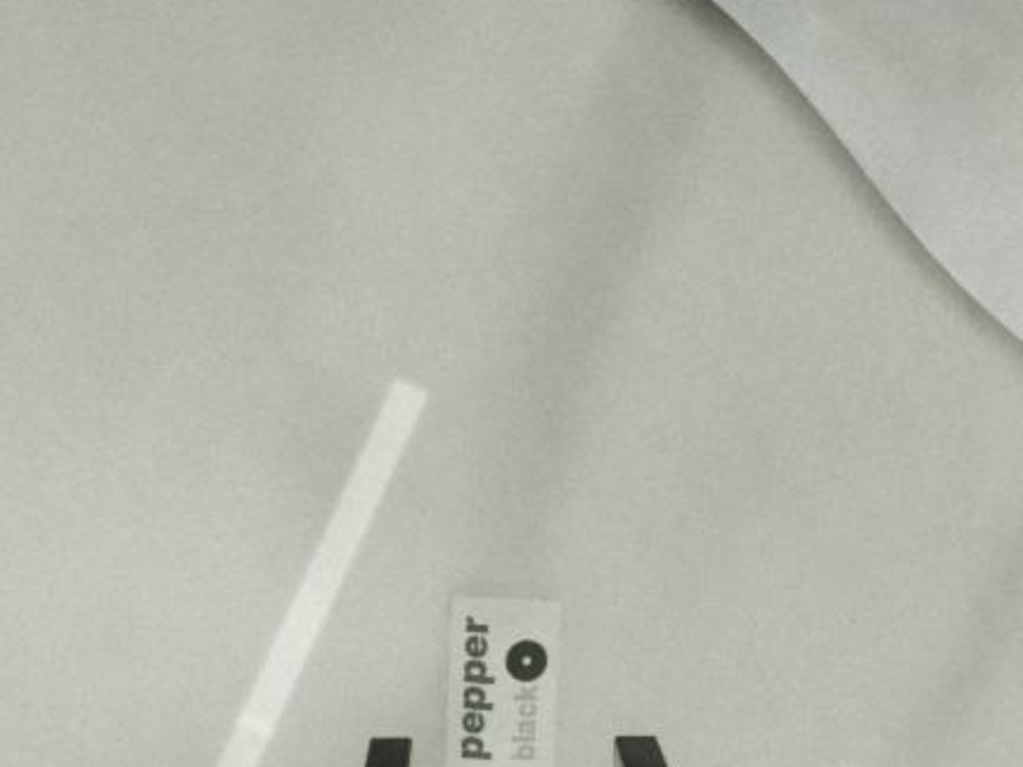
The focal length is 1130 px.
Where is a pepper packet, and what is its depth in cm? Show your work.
Location: (484, 744)
Endpoints: (447, 686), (556, 690)
Size in pixels = √((556 - 447)² + (690 - 686)²) = 109 px
True size ≈ 2.2 cm
Depth = focal length · true size / size in pixels = 1130 · 2.2 / 109 = 22.8 cm
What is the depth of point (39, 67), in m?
0.23
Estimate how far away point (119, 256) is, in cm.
22.9
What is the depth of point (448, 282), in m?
0.23
